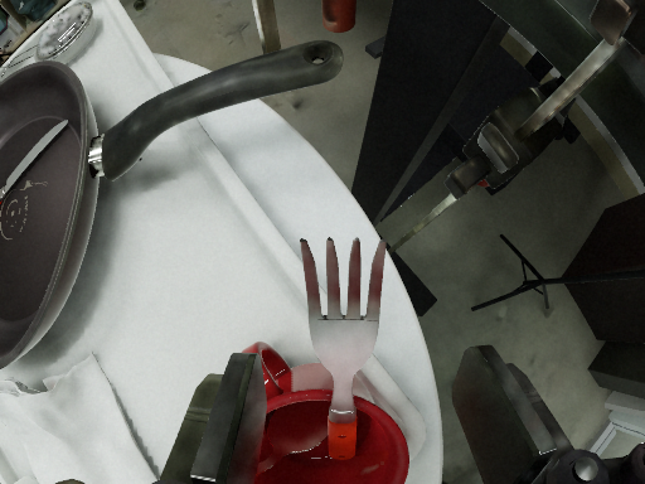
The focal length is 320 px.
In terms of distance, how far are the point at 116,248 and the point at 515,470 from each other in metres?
0.280

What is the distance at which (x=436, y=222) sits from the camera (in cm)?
98.5

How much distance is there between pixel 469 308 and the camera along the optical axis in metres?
0.936

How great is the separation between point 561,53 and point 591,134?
149.4 centimetres

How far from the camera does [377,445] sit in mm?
169

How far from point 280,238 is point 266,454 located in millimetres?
143

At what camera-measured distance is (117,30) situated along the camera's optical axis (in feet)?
0.890

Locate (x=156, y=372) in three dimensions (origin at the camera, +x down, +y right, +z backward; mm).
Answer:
(100, -128, -211)

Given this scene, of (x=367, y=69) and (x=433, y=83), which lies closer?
(x=433, y=83)

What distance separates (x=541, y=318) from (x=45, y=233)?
1272 millimetres

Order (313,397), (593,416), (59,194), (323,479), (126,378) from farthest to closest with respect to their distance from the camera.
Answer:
1. (593,416)
2. (59,194)
3. (126,378)
4. (323,479)
5. (313,397)

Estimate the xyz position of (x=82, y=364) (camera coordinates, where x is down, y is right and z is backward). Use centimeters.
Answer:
(10.1, -19.7, -20.0)

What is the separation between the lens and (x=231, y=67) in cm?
16.6

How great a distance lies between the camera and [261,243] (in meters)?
0.214

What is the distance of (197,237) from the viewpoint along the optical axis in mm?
230

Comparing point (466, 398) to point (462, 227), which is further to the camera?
point (462, 227)

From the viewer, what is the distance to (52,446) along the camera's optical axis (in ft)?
0.562
